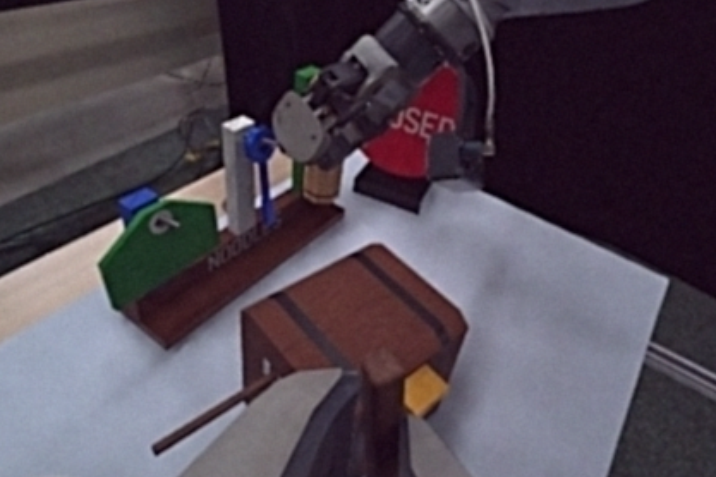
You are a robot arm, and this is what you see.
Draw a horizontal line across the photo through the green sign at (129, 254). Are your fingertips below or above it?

In the photo, the fingertips are below the green sign at (129, 254).

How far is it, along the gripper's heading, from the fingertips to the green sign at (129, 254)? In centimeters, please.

27.1 cm.

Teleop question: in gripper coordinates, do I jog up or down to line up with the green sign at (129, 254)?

The gripper should go down.

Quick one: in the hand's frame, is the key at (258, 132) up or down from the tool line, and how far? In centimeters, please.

You'd move 4.9 cm down.

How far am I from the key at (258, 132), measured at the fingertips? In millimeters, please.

The key at (258, 132) is 391 mm away.

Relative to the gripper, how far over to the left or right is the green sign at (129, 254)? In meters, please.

0.205 m left or so.

